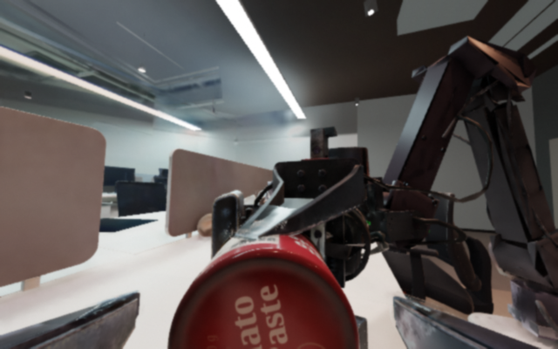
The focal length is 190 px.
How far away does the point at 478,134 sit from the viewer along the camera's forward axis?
0.28m

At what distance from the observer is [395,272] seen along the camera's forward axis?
1.32 metres

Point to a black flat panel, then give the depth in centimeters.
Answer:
[117, 227], 87.7 centimeters

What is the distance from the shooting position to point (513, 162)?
0.856 ft

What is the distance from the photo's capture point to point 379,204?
0.22 meters

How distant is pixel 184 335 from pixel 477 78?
39.5 centimetres

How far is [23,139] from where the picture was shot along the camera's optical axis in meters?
0.36

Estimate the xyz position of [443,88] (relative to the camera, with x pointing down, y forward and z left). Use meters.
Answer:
(-0.111, 0.245, -0.212)

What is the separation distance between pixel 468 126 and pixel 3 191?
0.79m

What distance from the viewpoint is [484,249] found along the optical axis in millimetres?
1210

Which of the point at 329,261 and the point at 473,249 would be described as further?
the point at 473,249

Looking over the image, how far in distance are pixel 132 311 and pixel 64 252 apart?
1.844 feet

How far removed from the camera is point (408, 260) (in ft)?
5.04

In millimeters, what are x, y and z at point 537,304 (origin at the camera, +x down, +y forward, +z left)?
(158, 232, -315)

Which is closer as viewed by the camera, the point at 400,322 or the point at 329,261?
the point at 400,322

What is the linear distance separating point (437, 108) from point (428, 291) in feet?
4.73

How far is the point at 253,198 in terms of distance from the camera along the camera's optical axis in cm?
82.3

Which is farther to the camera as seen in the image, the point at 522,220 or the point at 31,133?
the point at 31,133
